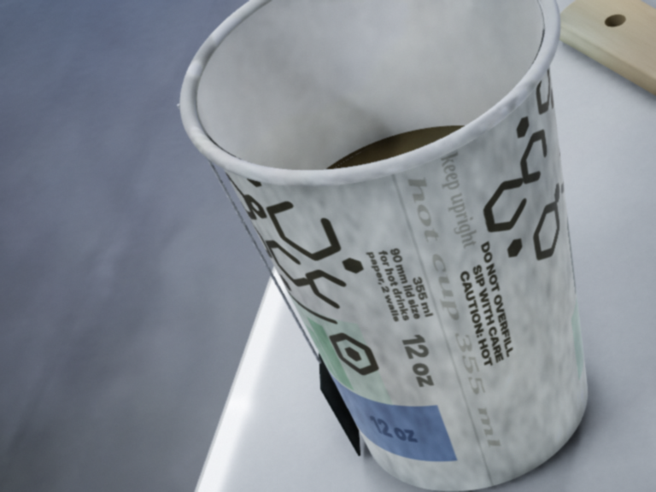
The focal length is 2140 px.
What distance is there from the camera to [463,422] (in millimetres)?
518

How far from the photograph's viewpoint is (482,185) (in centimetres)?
47.2

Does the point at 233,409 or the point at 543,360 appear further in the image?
the point at 233,409

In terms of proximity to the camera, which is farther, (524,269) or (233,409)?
(233,409)

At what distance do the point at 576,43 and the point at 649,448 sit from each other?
17.7 centimetres

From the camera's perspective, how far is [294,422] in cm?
57.4

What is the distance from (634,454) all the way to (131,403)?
142.8 cm

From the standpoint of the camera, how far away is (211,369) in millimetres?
1942

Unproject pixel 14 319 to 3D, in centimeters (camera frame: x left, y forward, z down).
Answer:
(30.5, 207.8, 7.1)

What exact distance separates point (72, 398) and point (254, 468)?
141.7 cm

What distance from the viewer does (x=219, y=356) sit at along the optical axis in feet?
6.407

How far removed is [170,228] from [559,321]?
1623 mm

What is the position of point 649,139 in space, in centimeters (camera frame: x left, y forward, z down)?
(-9.5, 62.8, -3.1)

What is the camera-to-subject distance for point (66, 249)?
2.144 metres

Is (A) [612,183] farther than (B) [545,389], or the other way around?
(A) [612,183]

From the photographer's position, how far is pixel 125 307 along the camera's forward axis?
2.047 metres

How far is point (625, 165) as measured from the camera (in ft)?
2.040
